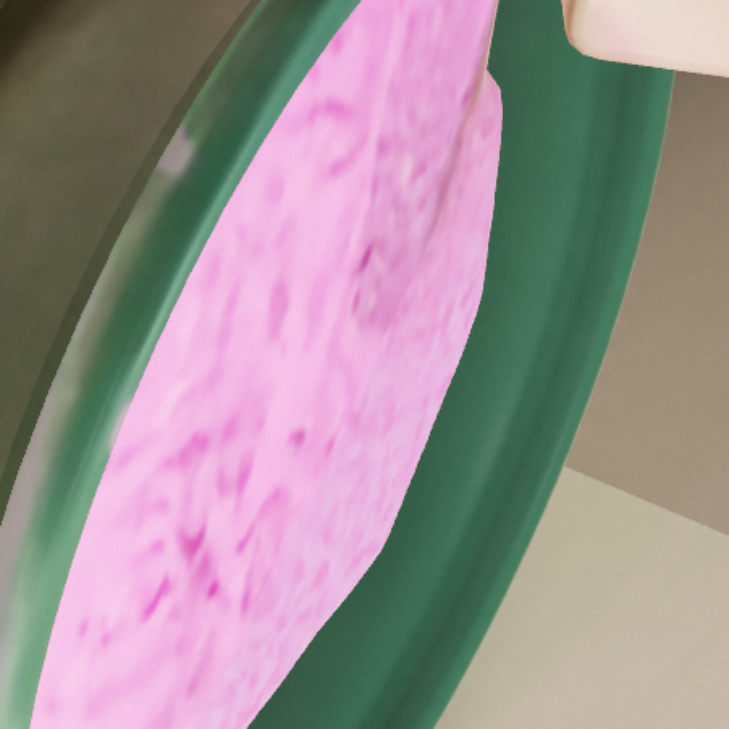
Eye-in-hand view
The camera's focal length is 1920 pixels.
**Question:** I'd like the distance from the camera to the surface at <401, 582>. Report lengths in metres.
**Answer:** 0.721

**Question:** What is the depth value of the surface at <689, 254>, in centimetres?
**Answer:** 101.7

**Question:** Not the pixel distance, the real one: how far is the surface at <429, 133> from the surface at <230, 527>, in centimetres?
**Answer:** 13.0

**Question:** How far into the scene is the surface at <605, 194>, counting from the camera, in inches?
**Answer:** 27.0

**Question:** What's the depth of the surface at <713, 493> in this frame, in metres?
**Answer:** 0.870

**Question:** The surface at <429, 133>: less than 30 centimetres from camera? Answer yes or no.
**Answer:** No.

